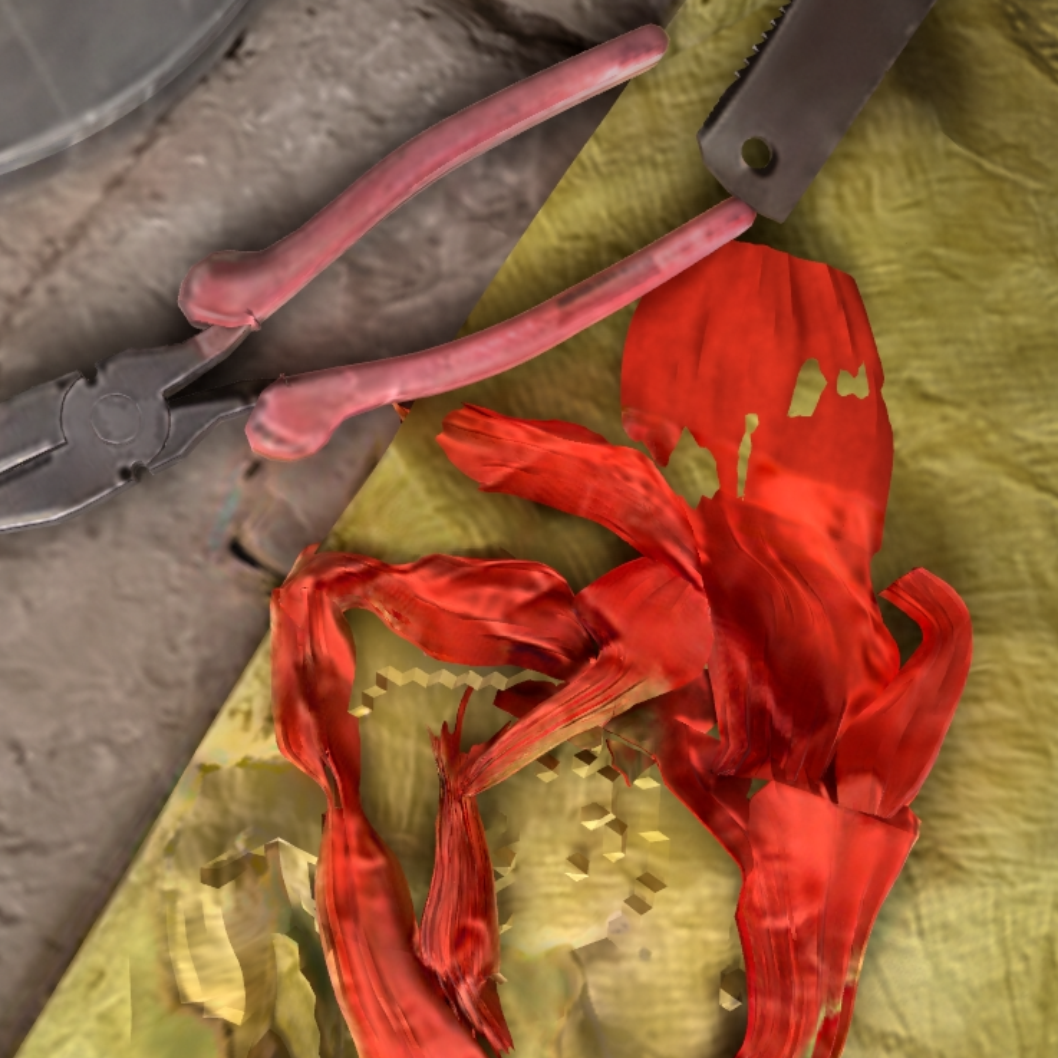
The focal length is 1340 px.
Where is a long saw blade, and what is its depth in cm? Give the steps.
Pixel: (863, 9)
Endpoints: (772, 25), (872, 94)
Apparent size = √((872 − 772)² + (94 − 25)²) = 121 px
Actual size ≈ 3.0 cm
Distance from the camera = focal length × actual size ÷ apparent size = 1340 × 3.0 ÷ 121 = 33.2 cm
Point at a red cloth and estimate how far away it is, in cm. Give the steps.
Pixel: (752, 609)
Endpoints: (270, 650), (973, 650)
Apparent size = 973 − 270 = 703 px
Actual size ≈ 16.0 cm
Distance from the camera = focal length × actual size ÷ apparent size = 1340 × 16.0 ÷ 703 = 30.5 cm
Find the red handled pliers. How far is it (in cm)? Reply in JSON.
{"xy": [121, 435], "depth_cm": 29.5}
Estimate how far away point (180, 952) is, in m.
0.281
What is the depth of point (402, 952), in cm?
28.4
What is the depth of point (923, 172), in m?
0.332
